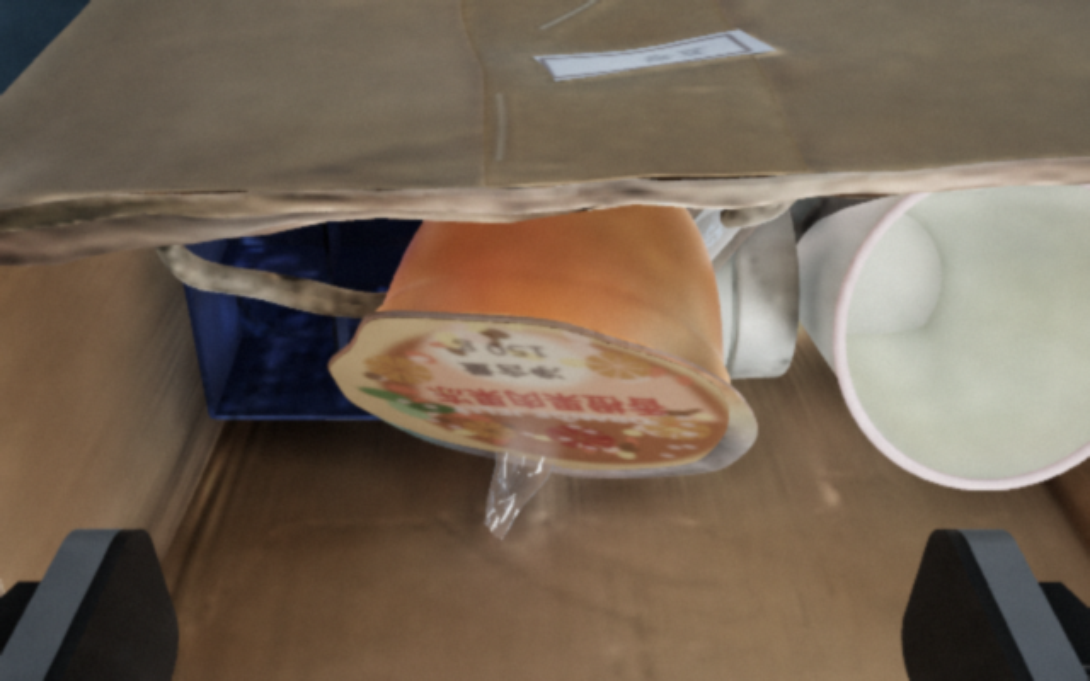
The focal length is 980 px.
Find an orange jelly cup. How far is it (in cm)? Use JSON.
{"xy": [547, 365], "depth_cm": 18.3}
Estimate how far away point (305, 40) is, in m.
0.175
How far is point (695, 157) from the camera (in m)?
0.127
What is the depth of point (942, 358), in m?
0.282
